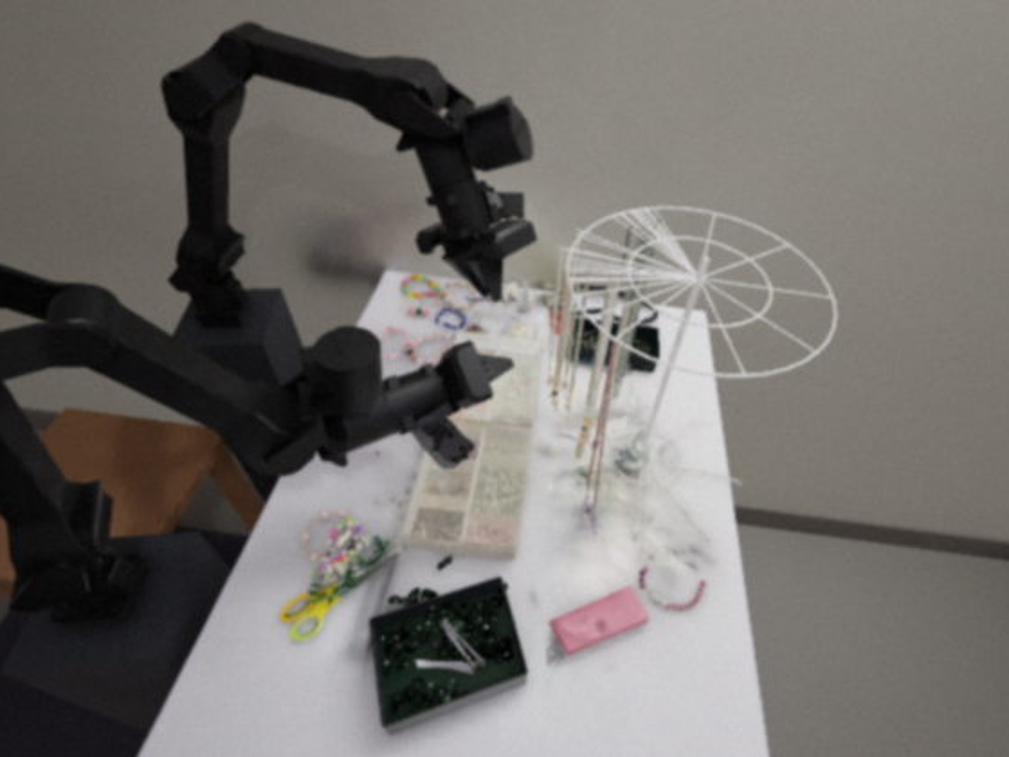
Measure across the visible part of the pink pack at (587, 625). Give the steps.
Physical size ≈ 10.5 cm
Opposite edges: (553, 640), (641, 602)
Apparent size = √((641 − 553)² + (640 − 602)²) = 96 px
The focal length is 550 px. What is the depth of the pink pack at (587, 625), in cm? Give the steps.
Distance = focal length × physical size ÷ apparent size = 550 × 10.5 ÷ 96 = 60.2 cm
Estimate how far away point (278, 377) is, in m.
0.929
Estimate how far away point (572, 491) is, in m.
0.724
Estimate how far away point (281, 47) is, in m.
0.562
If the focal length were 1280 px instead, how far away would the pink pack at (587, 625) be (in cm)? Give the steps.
Distance = focal length × physical size ÷ apparent size = 1280 × 10.5 ÷ 96 = 140.0 cm
